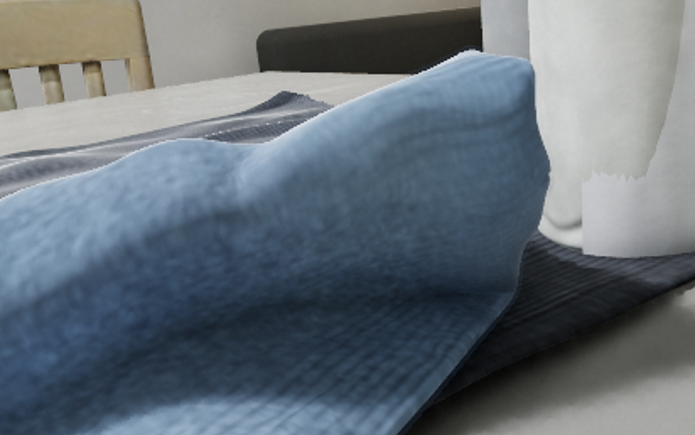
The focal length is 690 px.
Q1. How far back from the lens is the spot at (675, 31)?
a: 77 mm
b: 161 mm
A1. b

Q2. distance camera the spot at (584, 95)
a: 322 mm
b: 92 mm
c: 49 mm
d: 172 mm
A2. d

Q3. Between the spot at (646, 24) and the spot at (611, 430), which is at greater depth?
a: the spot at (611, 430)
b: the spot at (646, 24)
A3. b

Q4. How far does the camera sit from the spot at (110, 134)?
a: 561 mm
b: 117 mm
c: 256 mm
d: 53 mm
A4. a

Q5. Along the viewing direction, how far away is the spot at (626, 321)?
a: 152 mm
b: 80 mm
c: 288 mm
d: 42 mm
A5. a

